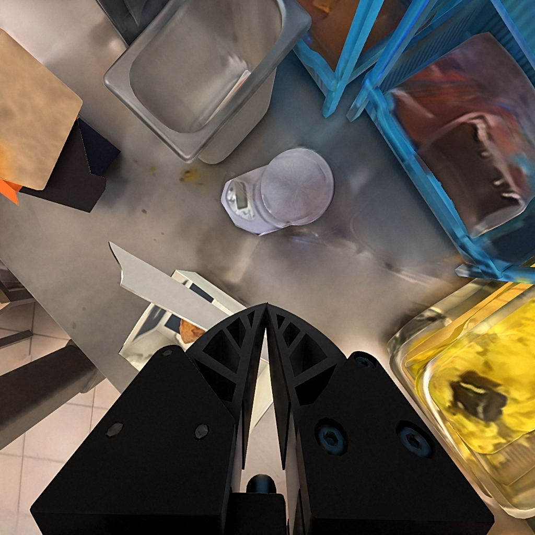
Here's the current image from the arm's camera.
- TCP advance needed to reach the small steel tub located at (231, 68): 20.8 cm
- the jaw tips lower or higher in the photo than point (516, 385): higher
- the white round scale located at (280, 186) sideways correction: 1.8 cm right
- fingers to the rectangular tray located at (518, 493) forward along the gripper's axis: 4.9 cm
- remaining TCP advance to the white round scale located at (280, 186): 16.1 cm
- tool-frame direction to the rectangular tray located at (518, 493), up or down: down
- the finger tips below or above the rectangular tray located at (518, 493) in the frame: above
